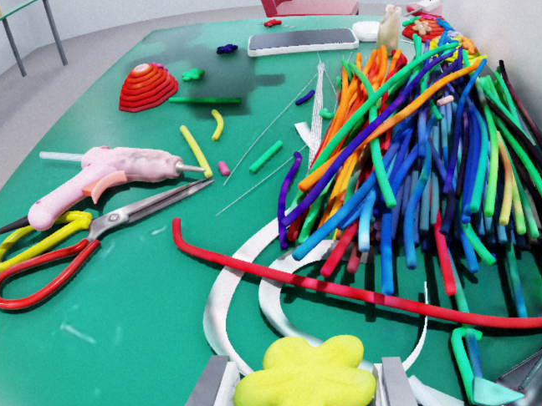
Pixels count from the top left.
Q1. how far forward must the claw go to be level with the long green pipe cleaner at (413, 63)
[cm] Answer in a sentence.
A1. Along the tool axis, the long green pipe cleaner at (413, 63) sits beyond the tool tip by 28.7 centimeters.

Q2. For the long green pipe cleaner at (413, 63), what's the left/right correction for the gripper? [cm] Answer in a sentence.
A2. The left/right gap between the gripper fingers and the long green pipe cleaner at (413, 63) measures 8.1 centimeters to the right.

